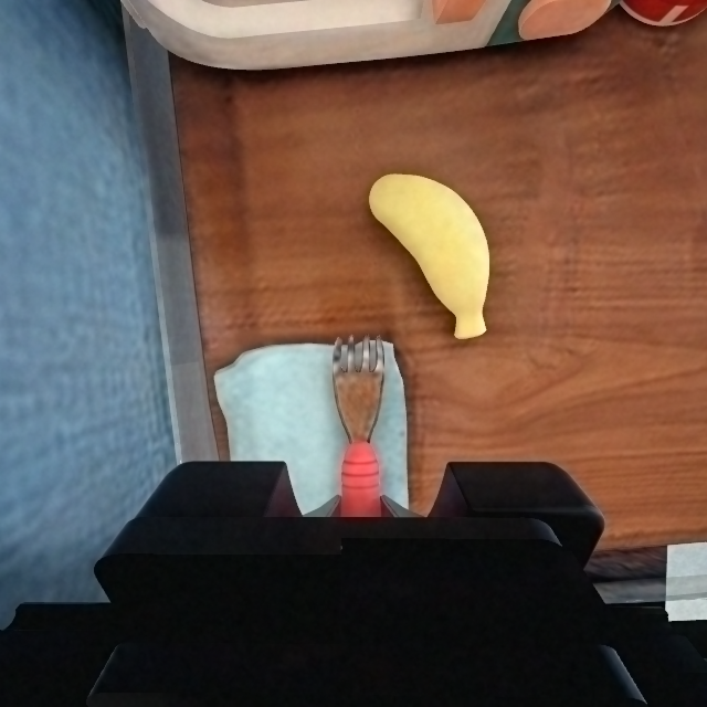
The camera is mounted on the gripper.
- distance from camera to the yellow banana located at (440, 236) (mm)?
- approximately 143 mm
- Estimate, in the real 3D scene, the distance from the spot at (546, 273) to the yellow banana located at (440, 236). In mm, please.
- approximately 76 mm
- How far back from the lens is the red handled fork located at (349, 399) (mm)?
- approximately 148 mm
- What's the camera's distance to the spot at (316, 111) (mm)?
- approximately 162 mm
- Quick check: how far is the red handled fork located at (349, 399) from the spot at (590, 612) (mm)?
- approximately 120 mm
